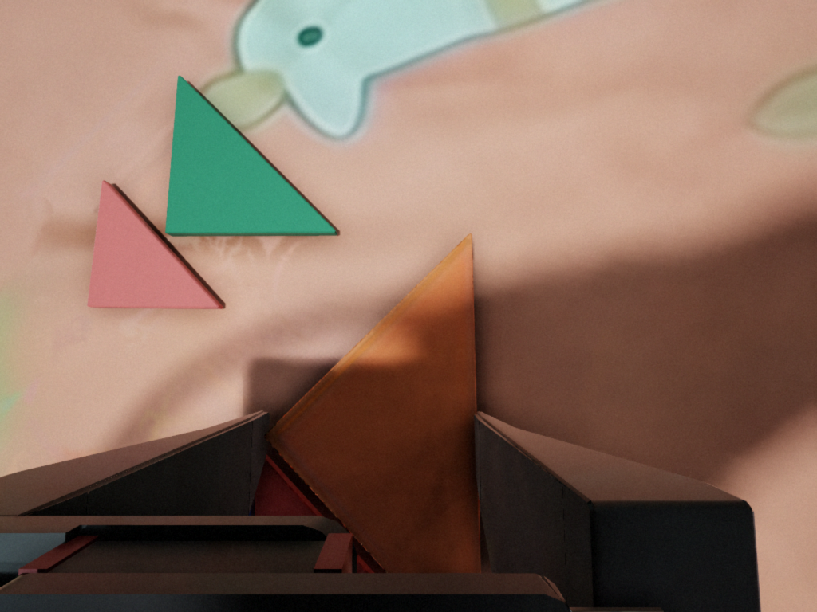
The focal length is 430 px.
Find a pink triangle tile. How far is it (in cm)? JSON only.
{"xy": [132, 264], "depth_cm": 14.4}
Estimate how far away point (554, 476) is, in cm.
6.4
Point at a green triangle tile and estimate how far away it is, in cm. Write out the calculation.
Position in the image: (207, 189)
Endpoints: (176, 236), (259, 153)
Apparent size = sqrt((259 - 176)^2 + (236 - 153)^2) = 117 px
Physical size ≈ 4.0 cm
Distance from the camera = focal length * physical size / apparent size = 430 * 4.0 / 117 = 14.7 cm
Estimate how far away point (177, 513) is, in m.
0.082
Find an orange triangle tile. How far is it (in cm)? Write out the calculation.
Position in the image: (367, 472)
Endpoints: (291, 408), (476, 403)
Apparent size = sqrt((476 - 291)^2 + (408 - 403)^2) = 185 px
Physical size ≈ 5.5 cm
Distance from the camera = focal length * physical size / apparent size = 430 * 5.5 / 185 = 12.8 cm
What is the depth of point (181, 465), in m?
0.084
